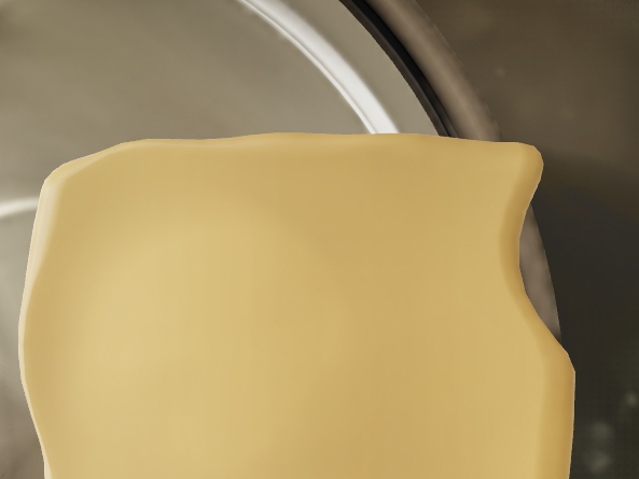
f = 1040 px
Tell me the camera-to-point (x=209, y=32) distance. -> About 10 inches.
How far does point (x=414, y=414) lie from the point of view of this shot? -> About 5 inches.
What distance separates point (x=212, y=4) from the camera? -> About 10 inches.
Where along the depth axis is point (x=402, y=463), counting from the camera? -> About 5 inches.
